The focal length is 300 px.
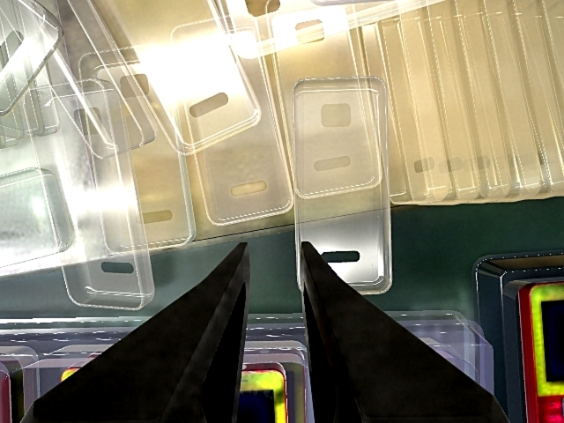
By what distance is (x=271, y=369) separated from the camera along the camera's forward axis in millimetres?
169

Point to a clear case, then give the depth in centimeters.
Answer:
[91, 224], 18.4 centimeters

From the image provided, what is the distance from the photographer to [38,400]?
0.042 m

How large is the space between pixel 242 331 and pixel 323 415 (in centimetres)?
3.3

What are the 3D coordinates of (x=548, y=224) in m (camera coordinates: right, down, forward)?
(0.174, 0.008, 0.199)

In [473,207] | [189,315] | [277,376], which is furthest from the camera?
[473,207]

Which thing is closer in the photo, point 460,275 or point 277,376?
point 277,376

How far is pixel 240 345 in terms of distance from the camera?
0.094m

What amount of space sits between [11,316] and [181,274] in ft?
0.382

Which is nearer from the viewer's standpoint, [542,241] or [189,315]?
[189,315]

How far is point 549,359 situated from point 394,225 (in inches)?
4.84

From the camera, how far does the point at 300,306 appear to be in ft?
0.659

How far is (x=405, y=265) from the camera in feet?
0.657

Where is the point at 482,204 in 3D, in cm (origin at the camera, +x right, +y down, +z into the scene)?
(13.1, -0.4, 19.9)

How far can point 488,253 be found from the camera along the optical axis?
0.200m

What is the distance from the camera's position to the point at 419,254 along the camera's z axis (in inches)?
7.87

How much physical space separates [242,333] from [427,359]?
0.063 metres

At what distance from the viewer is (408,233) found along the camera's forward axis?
0.655 ft
